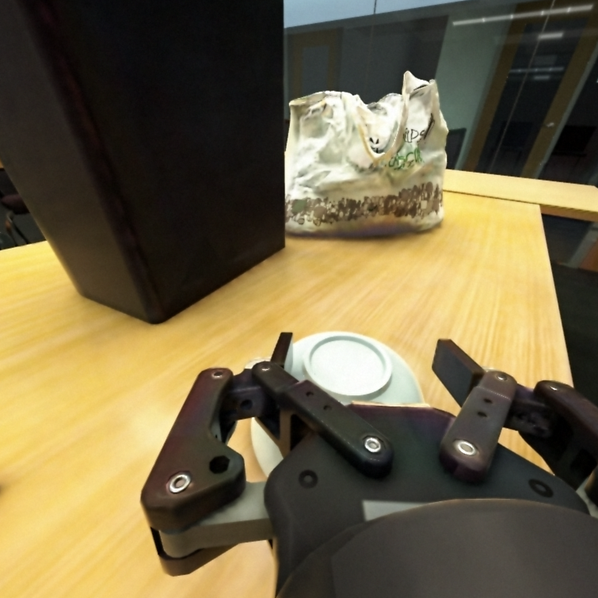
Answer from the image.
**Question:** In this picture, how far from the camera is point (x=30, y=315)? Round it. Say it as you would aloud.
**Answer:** thirty-one centimetres

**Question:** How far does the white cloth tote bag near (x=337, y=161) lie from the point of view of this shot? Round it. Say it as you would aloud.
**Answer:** fifty centimetres

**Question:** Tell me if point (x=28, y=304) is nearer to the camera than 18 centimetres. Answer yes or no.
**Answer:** no

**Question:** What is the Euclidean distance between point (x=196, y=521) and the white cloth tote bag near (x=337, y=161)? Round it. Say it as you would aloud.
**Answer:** fifty-four centimetres

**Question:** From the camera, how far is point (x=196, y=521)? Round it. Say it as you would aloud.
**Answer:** six centimetres

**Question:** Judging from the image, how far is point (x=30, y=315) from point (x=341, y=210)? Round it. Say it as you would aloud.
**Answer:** forty-seven centimetres

